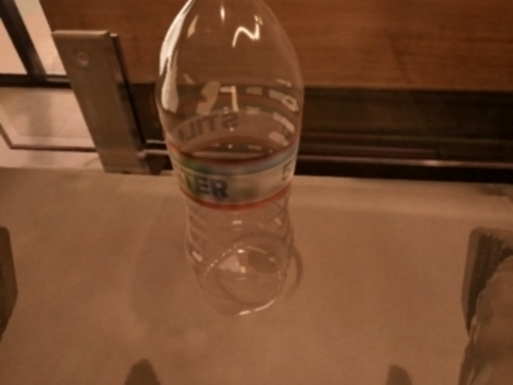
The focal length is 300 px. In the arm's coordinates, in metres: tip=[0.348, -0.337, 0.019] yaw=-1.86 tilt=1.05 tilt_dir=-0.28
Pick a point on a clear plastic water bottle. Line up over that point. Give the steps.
Clear plastic water bottle: at (243, 220)
Where the gripper would land: (246, 372)
Gap right in the image ≈ 0.000 m
Gap up in the image ≈ 0.034 m
Image right, in the arm's axes = (cos(yaw), sin(yaw)) = (cos(-1.86), sin(-1.86)) = (-0.285, -0.958)
Image up, in the arm's axes = (-sin(yaw), cos(yaw)) = (0.958, -0.285)
Move = gap right * image right + gap up * image up = 0.000 * (-0.285, -0.958) + 0.034 * (0.958, -0.285) = (0.033, -0.010) m
Goal = tip + move = (0.348, -0.337) + (0.033, -0.010) = (0.381, -0.347) m
Length of the move = sqrt(0.033^2 + (-0.010)^2) = 0.034 m
Lined up already (within 0.02 m)? 0.034 >= 0.02, so no
